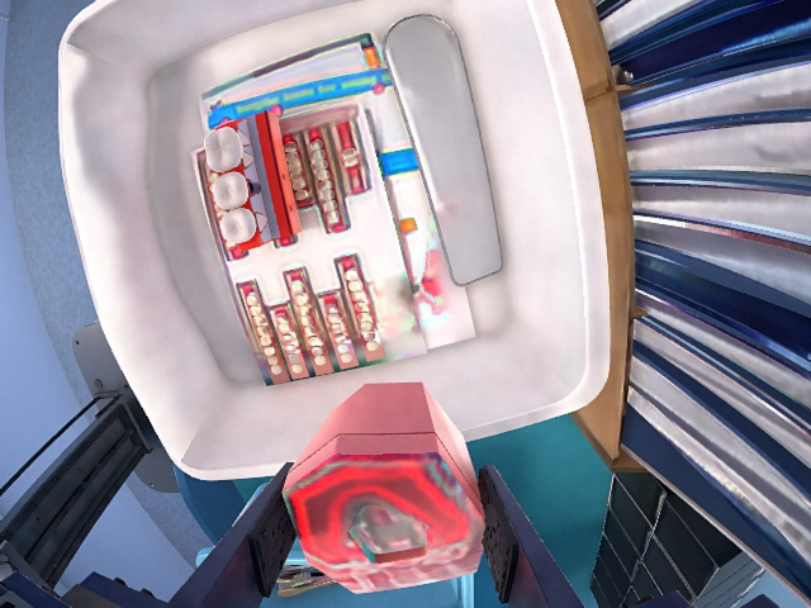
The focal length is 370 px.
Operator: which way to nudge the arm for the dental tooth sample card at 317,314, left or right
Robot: Left.
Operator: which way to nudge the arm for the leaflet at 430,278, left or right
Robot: Right.
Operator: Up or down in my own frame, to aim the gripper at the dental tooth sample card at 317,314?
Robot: Up.
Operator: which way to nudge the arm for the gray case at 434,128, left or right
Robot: Right.
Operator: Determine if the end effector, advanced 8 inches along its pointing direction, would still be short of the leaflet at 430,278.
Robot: No.
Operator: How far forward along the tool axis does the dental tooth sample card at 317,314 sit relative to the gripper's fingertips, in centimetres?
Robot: Approximately 14.9 centimetres.
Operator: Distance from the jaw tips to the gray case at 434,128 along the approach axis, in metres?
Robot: Approximately 0.115 metres.
